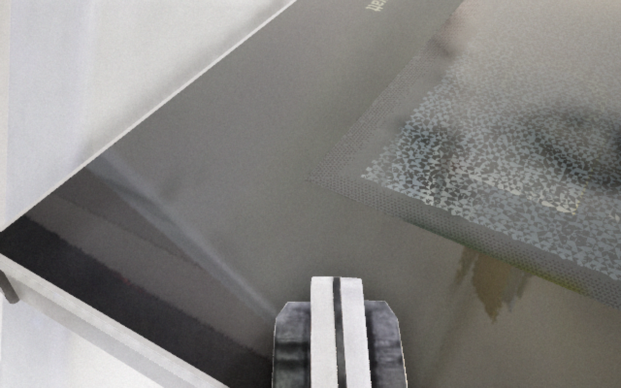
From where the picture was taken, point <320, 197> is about 183 millimetres away.
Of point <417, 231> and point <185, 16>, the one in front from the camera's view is point <417, 231>.
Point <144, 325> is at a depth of 152 millimetres.
